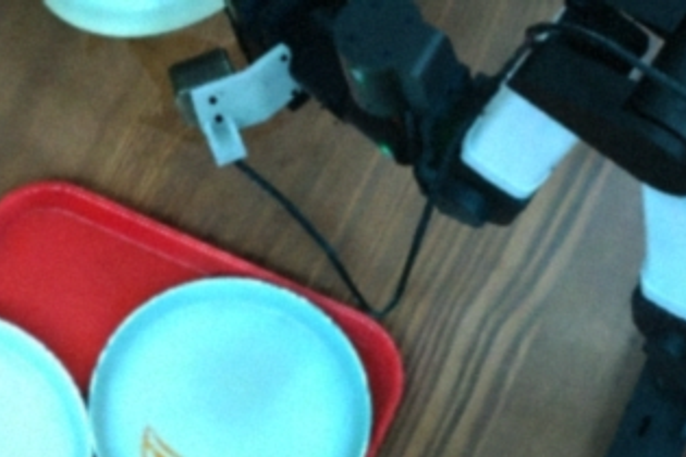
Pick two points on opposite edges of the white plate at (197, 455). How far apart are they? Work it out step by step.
Physical span ≈ 18.3 cm
Edge pixels: (89, 413), (369, 413)
Span in the image = 369 - 89 = 280 px
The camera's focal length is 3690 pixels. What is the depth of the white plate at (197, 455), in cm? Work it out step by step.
Distance = focal length * physical span / span in the image = 3690 * 18.3 / 280 = 241.2 cm
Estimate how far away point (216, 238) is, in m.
2.465
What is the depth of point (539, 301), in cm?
247.5
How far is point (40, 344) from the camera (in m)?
2.398
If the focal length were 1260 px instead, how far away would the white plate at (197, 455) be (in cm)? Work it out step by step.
Distance = focal length * physical span / span in the image = 1260 * 18.3 / 280 = 82.3 cm
